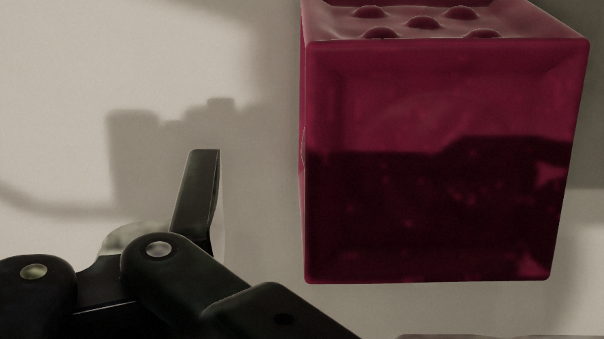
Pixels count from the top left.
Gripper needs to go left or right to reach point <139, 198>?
Looks like left.
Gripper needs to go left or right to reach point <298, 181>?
Looks like left.
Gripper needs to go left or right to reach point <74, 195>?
Looks like left.
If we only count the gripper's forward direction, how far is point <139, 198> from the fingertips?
About 0.031 metres.
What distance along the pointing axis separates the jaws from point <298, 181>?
Point <298, 181> is 0.023 metres ahead.
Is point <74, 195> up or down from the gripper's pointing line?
Go down.
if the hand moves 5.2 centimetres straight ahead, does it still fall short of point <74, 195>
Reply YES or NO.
NO.
